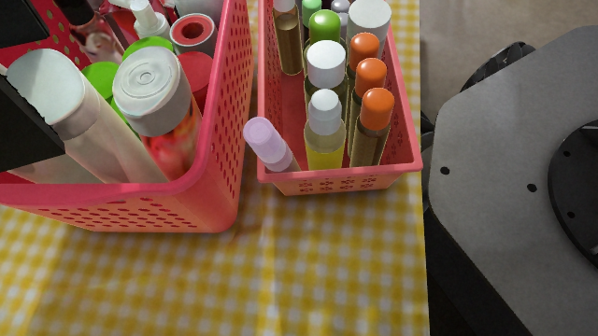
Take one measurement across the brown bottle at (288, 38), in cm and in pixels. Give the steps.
Physical size ≈ 2.6 cm
Endpoints: (276, 41), (300, 37)
Size in pixels = √((300 − 276)² + (41 − 37)²) = 24 px
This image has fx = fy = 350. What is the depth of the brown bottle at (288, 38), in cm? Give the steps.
Distance from the camera = focal length × physical size / size in pixels = 350 × 2.6 / 24 = 37.9 cm
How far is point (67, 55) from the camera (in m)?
0.342
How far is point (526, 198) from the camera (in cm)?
45.6
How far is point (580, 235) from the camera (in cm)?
42.1
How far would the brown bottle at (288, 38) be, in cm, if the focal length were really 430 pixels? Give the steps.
Distance from the camera = focal length × physical size / size in pixels = 430 × 2.6 / 24 = 46.6 cm
